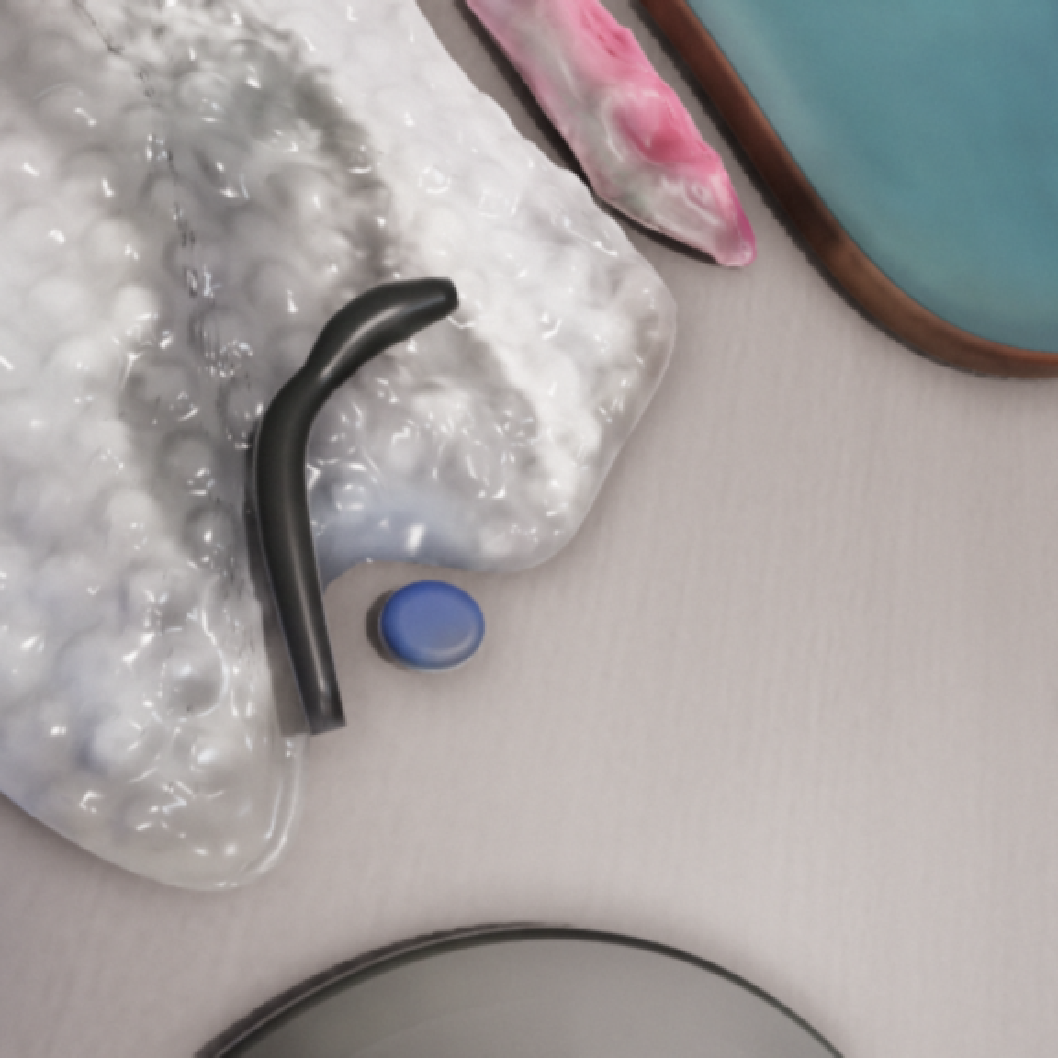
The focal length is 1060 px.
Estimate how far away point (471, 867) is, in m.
0.138
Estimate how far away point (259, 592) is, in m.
0.133
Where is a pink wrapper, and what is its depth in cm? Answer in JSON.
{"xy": [649, 129], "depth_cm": 17.5}
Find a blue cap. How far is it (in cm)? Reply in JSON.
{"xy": [421, 618], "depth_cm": 13.9}
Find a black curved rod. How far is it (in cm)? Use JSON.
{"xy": [315, 386], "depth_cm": 13.5}
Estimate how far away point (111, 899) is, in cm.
12.5
